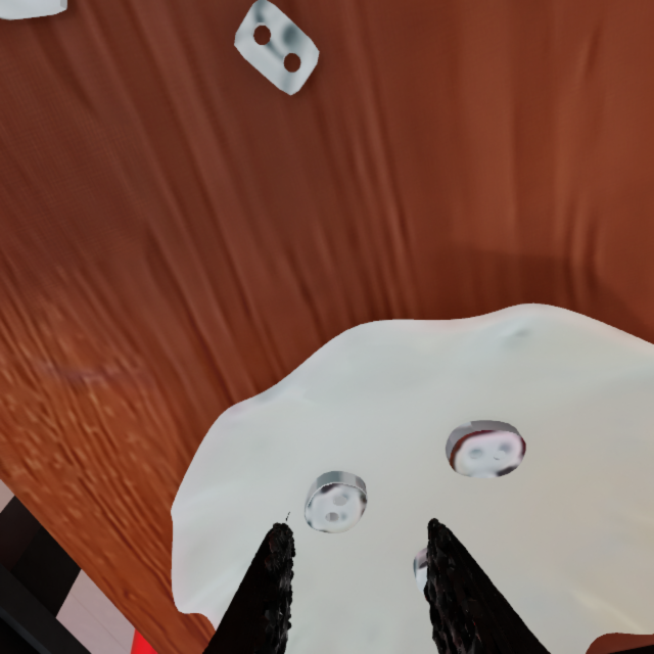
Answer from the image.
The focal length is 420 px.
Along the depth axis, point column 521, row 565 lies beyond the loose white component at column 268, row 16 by 8.6 cm.
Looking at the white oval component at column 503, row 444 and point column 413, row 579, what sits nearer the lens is the white oval component at column 503, row 444.
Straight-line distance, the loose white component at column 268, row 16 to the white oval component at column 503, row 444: 14.1 cm.
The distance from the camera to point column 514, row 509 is 16.6 cm.
